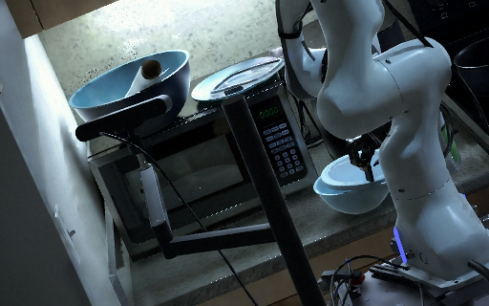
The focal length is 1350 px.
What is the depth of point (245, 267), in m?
2.919
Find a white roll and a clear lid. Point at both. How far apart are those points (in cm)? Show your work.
White roll: at (139, 82), depth ≈ 294.6 cm
Clear lid: at (248, 76), depth ≈ 317.2 cm
Offset across the image ≈ 23.9 cm
Depth offset = 317.2 - 294.6 = 22.6 cm
Straight-line distance = √(offset across the image² + depth offset²) = √(23.9² + 22.6²) = 32.9 cm
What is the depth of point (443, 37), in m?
3.297
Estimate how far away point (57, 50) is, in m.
3.333
